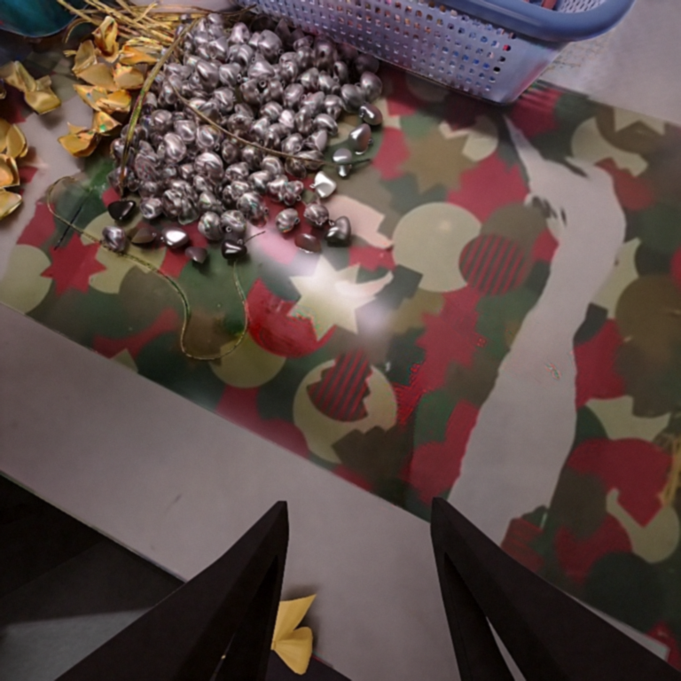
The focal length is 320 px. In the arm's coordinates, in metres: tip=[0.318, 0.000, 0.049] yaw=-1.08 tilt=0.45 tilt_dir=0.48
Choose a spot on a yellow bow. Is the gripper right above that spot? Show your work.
Yellow bow: pixel (292, 646)
Where the gripper would land: (355, 468)
Gap right in the image ≈ -0.031 m
Gap up in the image ≈ -0.080 m
Image right, in the arm's axes = (cos(yaw), sin(yaw)) = (cos(-1.08), sin(-1.08)) = (0.471, -0.882)
Image up, in the arm's axes = (-sin(yaw), cos(yaw)) = (0.882, 0.471)
Move = gap right · image right + gap up · image up = -0.031 · (0.471, -0.882) + (-0.080) · (0.882, 0.471) = (-0.085, -0.010) m
Goal = tip + move = (0.318, 0.000) + (-0.085, -0.010) = (0.233, -0.010) m
Length of the move = √((-0.085)² + (-0.010)²) = 0.086 m
Lined up (within 0.02 m)? 0.086 ≥ 0.02, so no
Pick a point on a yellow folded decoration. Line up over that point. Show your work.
Yellow folded decoration: pixel (102, 74)
Where the gripper would land: (355, 468)
Gap right in the image ≈ -0.167 m
Gap up in the image ≈ 0.251 m
Image right, in the arm's axes = (cos(yaw), sin(yaw)) = (cos(-1.08), sin(-1.08)) = (0.471, -0.882)
Image up, in the arm's axes = (-sin(yaw), cos(yaw)) = (0.882, 0.471)
Move = gap right · image right + gap up · image up = -0.167 · (0.471, -0.882) + 0.251 · (0.882, 0.471) = (0.143, 0.266) m
Goal = tip + move = (0.318, 0.000) + (0.143, 0.266) = (0.461, 0.266) m
Length of the move = √(0.143² + 0.266²) = 0.302 m
Lined up already (within 0.02 m)? 0.302 ≥ 0.02, so no
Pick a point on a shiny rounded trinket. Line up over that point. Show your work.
Shiny rounded trinket: pixel (117, 234)
Where the gripper would land: (355, 468)
Gap right in the image ≈ -0.145 m
Gap up in the image ≈ 0.136 m
Image right, in the arm's axes = (cos(yaw), sin(yaw)) = (cos(-1.08), sin(-1.08)) = (0.471, -0.882)
Image up, in the arm's axes = (-sin(yaw), cos(yaw)) = (0.882, 0.471)
Move = gap right · image right + gap up · image up = -0.145 · (0.471, -0.882) + 0.136 · (0.882, 0.471) = (0.052, 0.192) m
Goal = tip + move = (0.318, 0.000) + (0.052, 0.192) = (0.370, 0.192) m
Length of the move = √(0.052² + 0.192²) = 0.199 m
Lined up already (within 0.02 m)? 0.199 ≥ 0.02, so no
